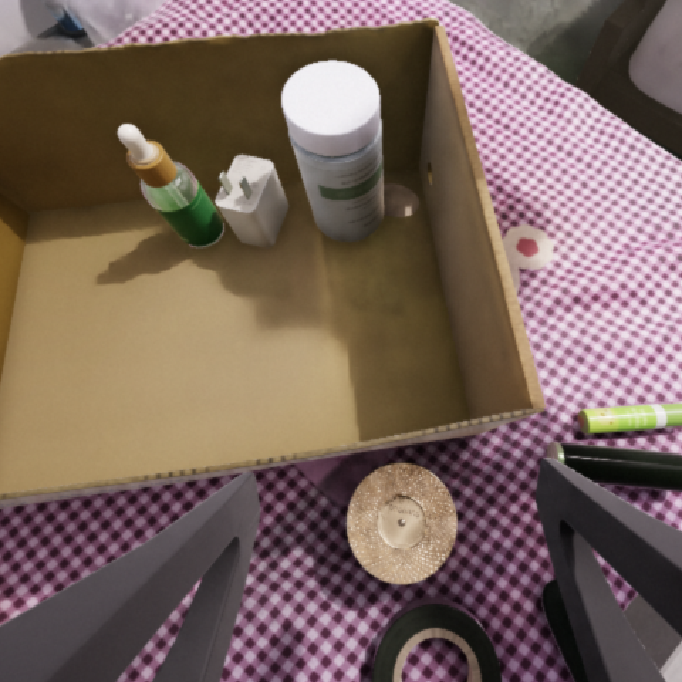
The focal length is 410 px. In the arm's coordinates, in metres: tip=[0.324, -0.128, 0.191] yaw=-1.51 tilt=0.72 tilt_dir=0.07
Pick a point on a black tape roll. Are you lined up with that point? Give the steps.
Black tape roll: at (395, 642)
Spot straight below the gripper: (394, 477)
Gap right in the picture ~ 0.000 m
Gap up in the picture ~ -0.078 m
Picture right, in the arm's axes = (cos(yaw), sin(yaw)) = (cos(-1.51), sin(-1.51)) = (0.061, -0.998)
Picture up, in the arm's axes = (-sin(yaw), cos(yaw)) = (0.998, 0.061)
Move = gap right * picture right + gap up * picture up = 0.000 * (0.061, -0.998) + (-0.078) * (0.998, 0.061) = (-0.078, -0.005) m
New position = tip + move = (0.324, -0.128) + (-0.078, -0.005) = (0.246, -0.133) m
Length of the move = sqrt((-0.078)**2 + (-0.005)**2) = 0.078 m
Lined up (within 0.02 m)? 0.078 >= 0.02, so no
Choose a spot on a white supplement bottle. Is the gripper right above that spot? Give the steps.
White supplement bottle: at (358, 176)
Spot straight below the gripper: (394, 477)
Gap right in the picture ~ -0.018 m
Gap up in the picture ~ 0.157 m
Picture right, in the arm's axes = (cos(yaw), sin(yaw)) = (cos(-1.51), sin(-1.51)) = (0.061, -0.998)
Picture up, in the arm's axes = (-sin(yaw), cos(yaw)) = (0.998, 0.061)
Move = gap right * picture right + gap up * picture up = -0.018 * (0.061, -0.998) + 0.157 * (0.998, 0.061) = (0.156, 0.028) m
New position = tip + move = (0.324, -0.128) + (0.156, 0.028) = (0.480, -0.100) m
Length of the move = sqrt(0.156**2 + 0.028**2) = 0.158 m
Lined up (within 0.02 m)? 0.158 >= 0.02, so no
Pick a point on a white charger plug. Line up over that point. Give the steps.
White charger plug: at (253, 201)
Spot straight below the gripper: (394, 477)
Gap right in the picture ~ -0.083 m
Gap up in the picture ~ 0.159 m
Picture right, in the arm's axes = (cos(yaw), sin(yaw)) = (cos(-1.51), sin(-1.51)) = (0.061, -0.998)
Picture up, in the arm's axes = (-sin(yaw), cos(yaw)) = (0.998, 0.061)
Move = gap right * picture right + gap up * picture up = -0.083 * (0.061, -0.998) + 0.159 * (0.998, 0.061) = (0.154, 0.093) m
New position = tip + move = (0.324, -0.128) + (0.154, 0.093) = (0.478, -0.035) m
Length of the move = sqrt(0.154**2 + 0.093**2) = 0.180 m
Lined up to begin with (within 0.02 m)? 0.180 >= 0.02, so no
